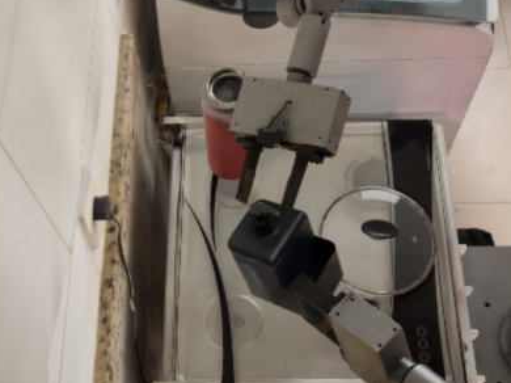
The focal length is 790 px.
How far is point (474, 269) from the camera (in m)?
1.94
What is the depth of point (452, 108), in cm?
173.1
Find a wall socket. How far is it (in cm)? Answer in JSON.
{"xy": [87, 219], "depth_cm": 109.7}
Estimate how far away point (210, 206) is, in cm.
143.1
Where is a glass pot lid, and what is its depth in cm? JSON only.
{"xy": [380, 236], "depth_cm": 132.7}
